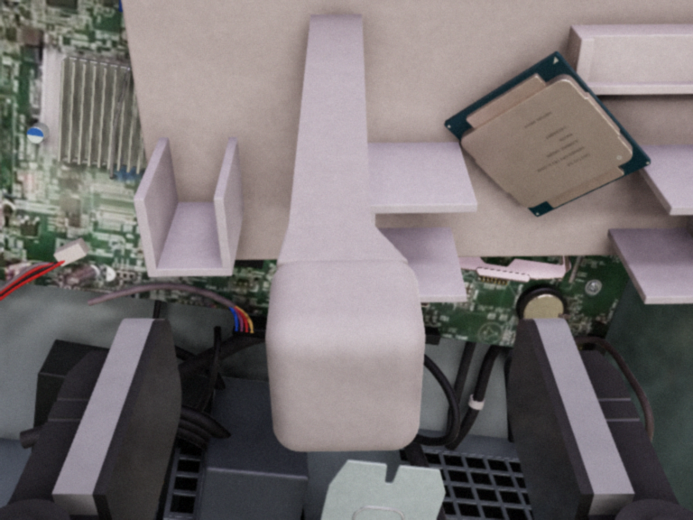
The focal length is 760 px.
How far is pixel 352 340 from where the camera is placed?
118 millimetres

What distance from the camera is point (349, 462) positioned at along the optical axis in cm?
30.2

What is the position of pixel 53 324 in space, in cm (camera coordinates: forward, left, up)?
(37.4, 14.5, -3.2)

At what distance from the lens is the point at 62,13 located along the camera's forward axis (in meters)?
0.301

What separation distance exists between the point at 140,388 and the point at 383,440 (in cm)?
4.4

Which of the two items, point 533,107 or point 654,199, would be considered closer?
point 533,107

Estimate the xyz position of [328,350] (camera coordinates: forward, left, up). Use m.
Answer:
(0.118, 0.003, -0.014)

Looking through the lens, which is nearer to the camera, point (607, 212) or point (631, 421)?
point (631, 421)

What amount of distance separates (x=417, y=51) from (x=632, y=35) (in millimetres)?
66

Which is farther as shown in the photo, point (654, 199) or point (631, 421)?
point (654, 199)

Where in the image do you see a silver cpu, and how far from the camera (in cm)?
(551,107), 23.7 cm

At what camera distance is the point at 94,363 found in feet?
0.389

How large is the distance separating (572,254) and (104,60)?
0.203 m

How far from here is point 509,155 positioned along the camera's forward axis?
10.03 inches

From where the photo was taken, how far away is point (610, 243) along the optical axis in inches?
11.29

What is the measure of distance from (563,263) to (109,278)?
203mm

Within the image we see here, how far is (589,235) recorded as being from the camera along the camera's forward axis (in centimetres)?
28.5

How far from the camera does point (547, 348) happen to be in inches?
4.54
